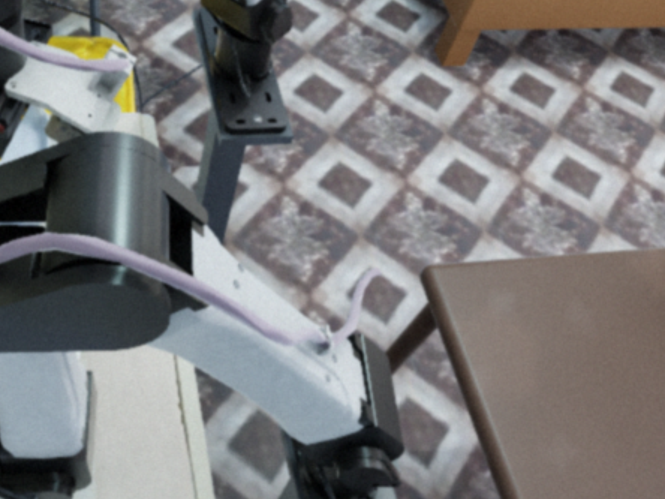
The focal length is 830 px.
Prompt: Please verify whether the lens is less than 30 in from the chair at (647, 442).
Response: no

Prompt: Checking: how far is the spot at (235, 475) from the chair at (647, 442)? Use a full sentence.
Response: In the real scene, the spot at (235, 475) and the chair at (647, 442) are separated by 24.5 in, point to point.

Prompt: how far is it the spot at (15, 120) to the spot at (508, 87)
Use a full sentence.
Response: As the crow flies, the spot at (15, 120) to the spot at (508, 87) is 67.6 in.

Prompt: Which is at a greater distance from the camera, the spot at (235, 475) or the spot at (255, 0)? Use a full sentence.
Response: Given the spot at (235, 475) and the spot at (255, 0), the farther one from the lens is the spot at (235, 475).

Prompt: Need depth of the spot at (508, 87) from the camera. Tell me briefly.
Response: The spot at (508, 87) is at a depth of 82.7 in.

